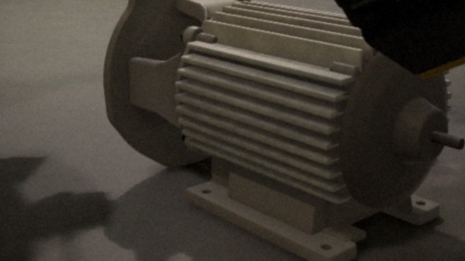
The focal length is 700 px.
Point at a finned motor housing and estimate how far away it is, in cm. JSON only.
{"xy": [288, 110], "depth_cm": 53.3}
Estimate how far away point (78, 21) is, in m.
1.755
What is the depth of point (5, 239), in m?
0.566
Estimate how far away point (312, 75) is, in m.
0.512
